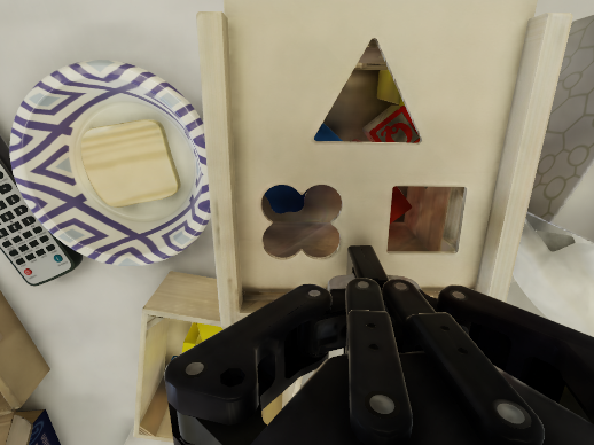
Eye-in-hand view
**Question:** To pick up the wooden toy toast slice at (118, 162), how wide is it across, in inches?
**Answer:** Around 2.8 in, I'd say.

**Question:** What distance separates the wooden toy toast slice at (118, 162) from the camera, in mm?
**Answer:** About 274 mm from the camera.

